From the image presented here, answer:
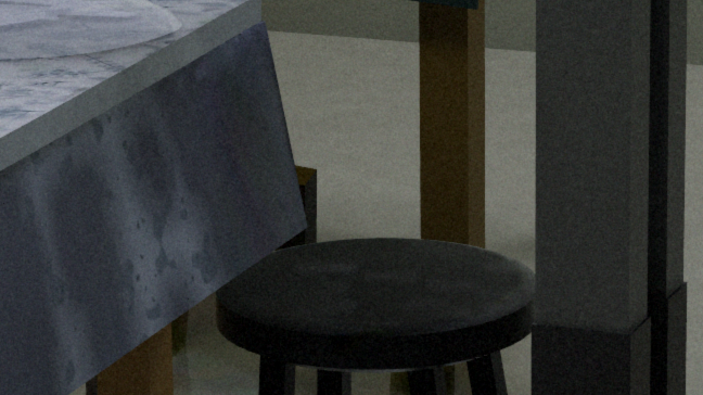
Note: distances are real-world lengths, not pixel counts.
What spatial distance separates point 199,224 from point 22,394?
0.342m

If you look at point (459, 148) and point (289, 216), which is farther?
point (459, 148)

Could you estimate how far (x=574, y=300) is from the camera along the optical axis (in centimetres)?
290.6

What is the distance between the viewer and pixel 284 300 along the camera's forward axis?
11.160 ft

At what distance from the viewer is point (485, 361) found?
3.516m

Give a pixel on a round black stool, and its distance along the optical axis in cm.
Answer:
(339,318), 334.9 cm

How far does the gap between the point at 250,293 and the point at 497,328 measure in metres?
0.229

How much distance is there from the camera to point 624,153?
9.379ft

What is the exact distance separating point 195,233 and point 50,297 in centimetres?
26.0

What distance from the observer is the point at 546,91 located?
112.96 inches

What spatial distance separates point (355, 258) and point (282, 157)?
0.844 ft

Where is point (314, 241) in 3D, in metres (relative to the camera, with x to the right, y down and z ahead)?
(-0.045, 0.053, 4.599)

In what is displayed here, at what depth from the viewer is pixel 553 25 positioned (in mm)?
2853

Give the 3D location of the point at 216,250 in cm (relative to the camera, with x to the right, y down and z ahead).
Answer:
(-11.2, 4.4, 315.8)

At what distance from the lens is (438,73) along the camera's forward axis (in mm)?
4440

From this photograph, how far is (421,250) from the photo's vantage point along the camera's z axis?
354.3 centimetres

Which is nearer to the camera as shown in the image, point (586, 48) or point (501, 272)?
point (586, 48)

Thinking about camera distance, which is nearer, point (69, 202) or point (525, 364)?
point (69, 202)
